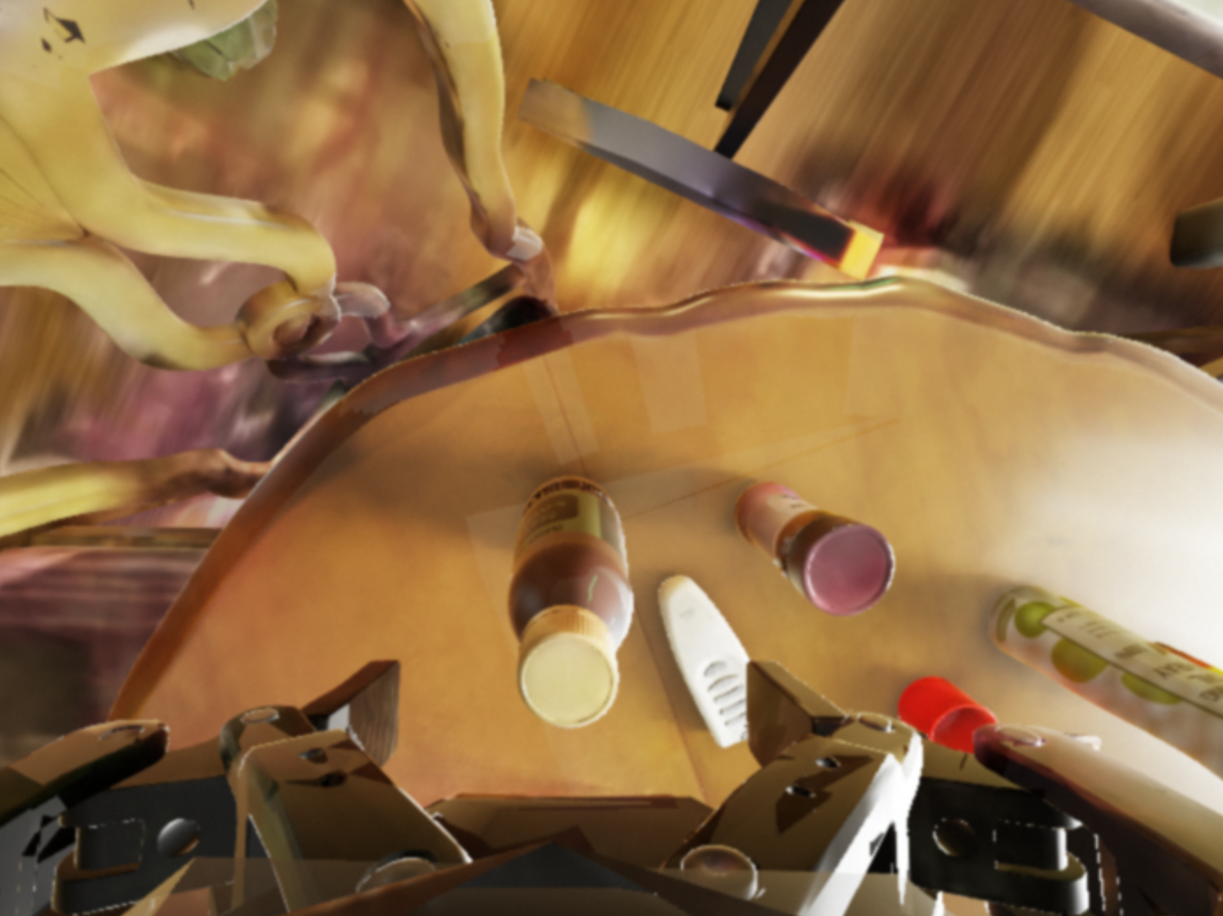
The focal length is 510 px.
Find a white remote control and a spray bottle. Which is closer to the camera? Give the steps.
White remote control: pixel (715, 645), depth ≈ 36.1 cm
Spray bottle: pixel (1167, 703), depth ≈ 27.0 cm
Compare the depths: 27.0 < 36.1
Closer to the camera: spray bottle
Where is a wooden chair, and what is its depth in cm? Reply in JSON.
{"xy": [15, 193], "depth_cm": 22.7}
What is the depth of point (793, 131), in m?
1.050
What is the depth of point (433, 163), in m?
1.053
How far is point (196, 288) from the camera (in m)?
1.082
